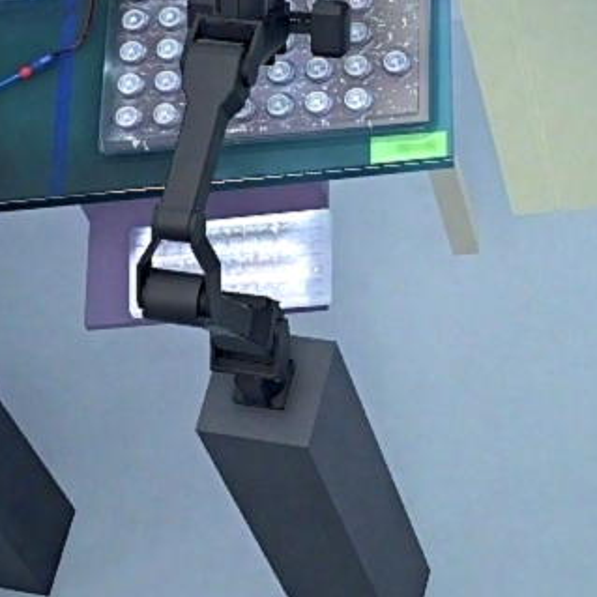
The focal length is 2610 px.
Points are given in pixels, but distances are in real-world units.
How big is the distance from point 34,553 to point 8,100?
74.3cm

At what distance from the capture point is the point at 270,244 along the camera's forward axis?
3264 millimetres

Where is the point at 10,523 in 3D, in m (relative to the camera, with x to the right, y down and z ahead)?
(-0.405, 0.315, 3.660)

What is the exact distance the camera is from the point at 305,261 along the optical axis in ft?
10.641

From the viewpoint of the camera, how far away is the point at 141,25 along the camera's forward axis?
3.334 metres

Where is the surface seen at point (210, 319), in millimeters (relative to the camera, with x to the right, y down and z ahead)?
(-93, 22, 2757)

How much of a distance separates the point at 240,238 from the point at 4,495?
59.8 centimetres

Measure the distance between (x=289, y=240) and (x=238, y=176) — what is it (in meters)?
0.103

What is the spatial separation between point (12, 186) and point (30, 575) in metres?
0.720

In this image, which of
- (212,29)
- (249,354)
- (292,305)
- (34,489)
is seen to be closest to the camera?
(212,29)

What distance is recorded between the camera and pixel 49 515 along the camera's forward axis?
380.0 cm

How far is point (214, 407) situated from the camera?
3.097 metres

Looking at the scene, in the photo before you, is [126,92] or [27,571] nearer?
[126,92]

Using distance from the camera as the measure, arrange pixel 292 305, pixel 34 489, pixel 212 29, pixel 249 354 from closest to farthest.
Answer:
pixel 212 29 < pixel 249 354 < pixel 292 305 < pixel 34 489

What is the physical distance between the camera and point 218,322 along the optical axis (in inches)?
111.46

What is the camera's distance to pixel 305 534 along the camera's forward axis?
130.60 inches

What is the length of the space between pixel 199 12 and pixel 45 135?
0.454 m

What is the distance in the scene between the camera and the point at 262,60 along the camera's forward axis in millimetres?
2842

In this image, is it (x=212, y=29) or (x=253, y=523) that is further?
(x=253, y=523)

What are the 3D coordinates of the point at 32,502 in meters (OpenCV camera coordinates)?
(-0.380, 0.292, 3.731)

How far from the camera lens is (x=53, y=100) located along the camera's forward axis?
10.981 feet

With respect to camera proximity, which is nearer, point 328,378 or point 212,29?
point 212,29

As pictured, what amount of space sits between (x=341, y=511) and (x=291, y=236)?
0.349 meters
